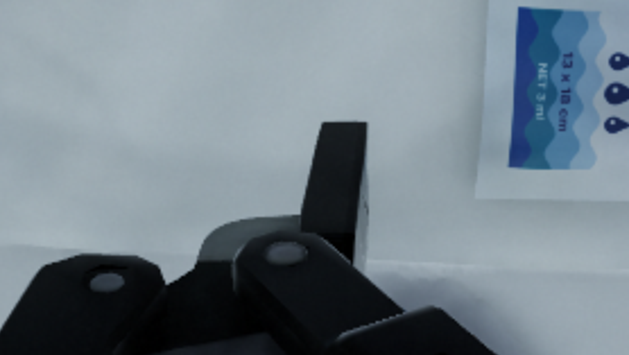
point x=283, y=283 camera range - 11 cm
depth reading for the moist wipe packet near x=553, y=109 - 22 cm
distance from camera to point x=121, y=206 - 25 cm
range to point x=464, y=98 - 23 cm
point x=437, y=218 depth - 24 cm
